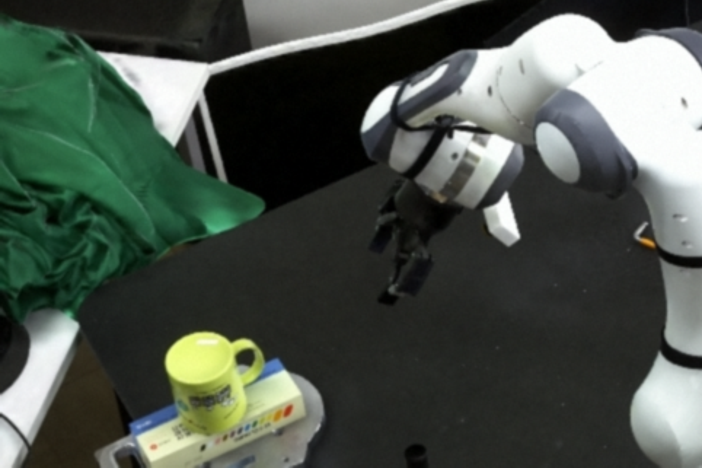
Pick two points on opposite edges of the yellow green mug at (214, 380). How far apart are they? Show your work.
Real span ≈ 12.5 cm
Edge pixels: (214, 332), (214, 434)
Span in pixels = 434 - 332 = 102 px
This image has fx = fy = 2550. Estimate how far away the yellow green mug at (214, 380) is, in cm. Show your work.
Distance = focal length × real span / span in pixels = 2550 × 12.5 / 102 = 312.5 cm
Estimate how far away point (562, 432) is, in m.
3.161
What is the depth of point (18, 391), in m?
3.330
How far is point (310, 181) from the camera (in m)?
4.257
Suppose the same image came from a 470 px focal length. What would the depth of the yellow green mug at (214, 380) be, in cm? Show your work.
Distance = focal length × real span / span in pixels = 470 × 12.5 / 102 = 57.6 cm
